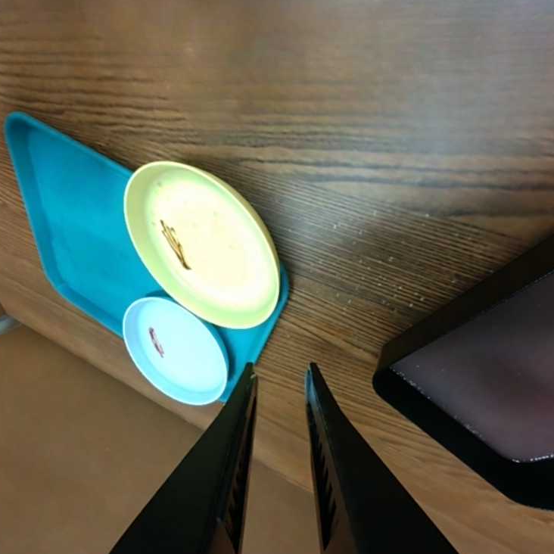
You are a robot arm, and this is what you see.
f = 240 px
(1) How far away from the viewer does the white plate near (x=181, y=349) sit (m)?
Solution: 0.367
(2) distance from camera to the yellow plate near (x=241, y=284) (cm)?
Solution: 25.8
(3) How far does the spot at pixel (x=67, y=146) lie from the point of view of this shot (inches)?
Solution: 11.2
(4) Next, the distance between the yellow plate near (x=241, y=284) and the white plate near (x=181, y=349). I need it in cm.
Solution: 18.6
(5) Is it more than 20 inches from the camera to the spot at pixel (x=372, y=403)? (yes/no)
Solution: No.
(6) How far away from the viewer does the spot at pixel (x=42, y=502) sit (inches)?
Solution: 15.3
